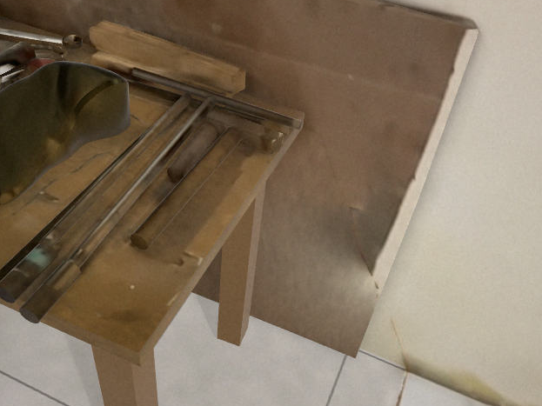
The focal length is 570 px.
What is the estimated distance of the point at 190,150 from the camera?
0.576 m

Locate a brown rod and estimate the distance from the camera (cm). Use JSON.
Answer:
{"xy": [163, 216], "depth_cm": 51.0}

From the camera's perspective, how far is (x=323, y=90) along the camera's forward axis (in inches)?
26.62

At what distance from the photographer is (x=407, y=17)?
1.937 ft

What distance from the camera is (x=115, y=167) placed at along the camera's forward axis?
549 mm

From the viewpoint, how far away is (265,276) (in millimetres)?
912

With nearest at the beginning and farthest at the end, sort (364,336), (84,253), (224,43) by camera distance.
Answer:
(84,253), (224,43), (364,336)

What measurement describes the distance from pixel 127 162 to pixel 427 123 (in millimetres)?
339

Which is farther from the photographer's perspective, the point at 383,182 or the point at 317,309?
the point at 317,309

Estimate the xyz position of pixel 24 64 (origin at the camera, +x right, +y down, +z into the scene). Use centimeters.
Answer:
(-29.1, -16.4, 66.9)

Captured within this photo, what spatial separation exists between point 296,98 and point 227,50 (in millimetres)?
102

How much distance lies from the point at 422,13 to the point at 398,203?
9.66 inches

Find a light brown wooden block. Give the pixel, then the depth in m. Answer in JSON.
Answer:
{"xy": [226, 80], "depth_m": 0.631}

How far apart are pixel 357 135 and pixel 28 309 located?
1.404 feet

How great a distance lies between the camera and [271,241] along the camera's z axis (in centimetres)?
86.0

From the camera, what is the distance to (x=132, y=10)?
0.706 m

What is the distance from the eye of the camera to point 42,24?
771mm

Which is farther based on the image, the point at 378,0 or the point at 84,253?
the point at 378,0

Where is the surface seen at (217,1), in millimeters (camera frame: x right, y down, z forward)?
(-62, -234, 657)
